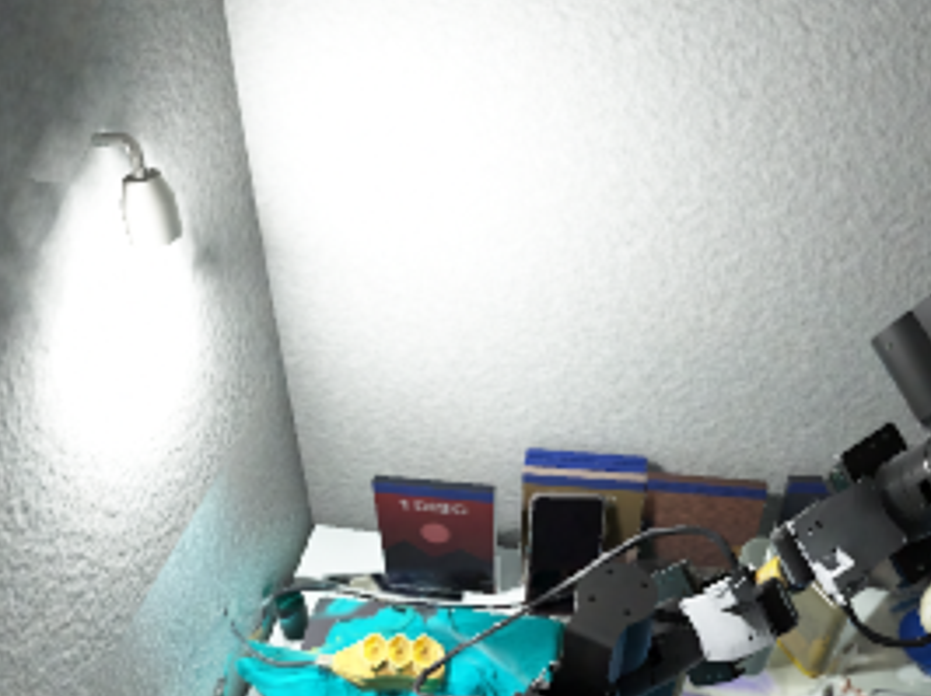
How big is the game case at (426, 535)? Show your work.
Real size ≈ 13.2 cm
Edges: (382, 535), (496, 535)
Apparent size = 496 - 382 = 114 px
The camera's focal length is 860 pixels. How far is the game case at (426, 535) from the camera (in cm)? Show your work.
Depth = focal length · real size / apparent size = 860 · 13.2 / 114 = 99.6 cm
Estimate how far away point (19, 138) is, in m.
0.500
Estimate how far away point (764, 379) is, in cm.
82.7
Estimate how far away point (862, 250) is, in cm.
71.6
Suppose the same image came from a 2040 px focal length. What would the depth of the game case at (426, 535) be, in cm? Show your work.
Depth = focal length · real size / apparent size = 2040 · 13.2 / 114 = 236.2 cm
